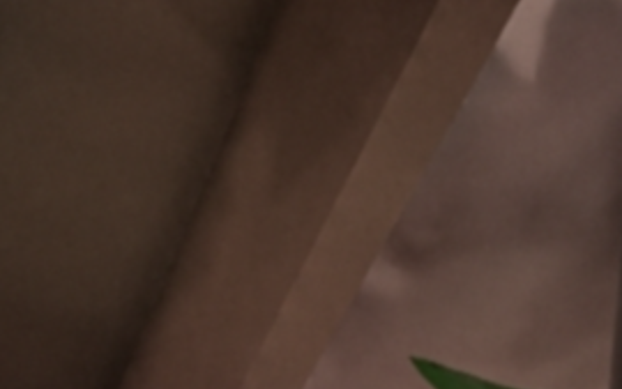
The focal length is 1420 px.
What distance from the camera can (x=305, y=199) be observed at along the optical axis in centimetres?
23.6

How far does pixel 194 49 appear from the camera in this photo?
13.06 inches

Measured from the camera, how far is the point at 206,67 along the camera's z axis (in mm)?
335

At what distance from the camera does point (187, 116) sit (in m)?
0.345

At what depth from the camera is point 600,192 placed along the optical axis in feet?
2.114

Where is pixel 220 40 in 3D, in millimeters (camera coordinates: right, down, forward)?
(-21, -35, 330)

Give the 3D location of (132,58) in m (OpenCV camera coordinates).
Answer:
(-0.041, -0.031, 0.334)

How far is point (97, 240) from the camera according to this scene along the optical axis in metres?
0.373

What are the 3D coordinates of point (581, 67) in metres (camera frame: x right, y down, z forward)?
(0.114, -0.053, 0.599)

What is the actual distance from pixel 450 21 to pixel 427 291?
1.652ft

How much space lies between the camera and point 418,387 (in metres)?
0.737

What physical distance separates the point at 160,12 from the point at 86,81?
0.090ft

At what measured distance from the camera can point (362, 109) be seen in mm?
215

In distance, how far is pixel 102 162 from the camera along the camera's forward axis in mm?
355
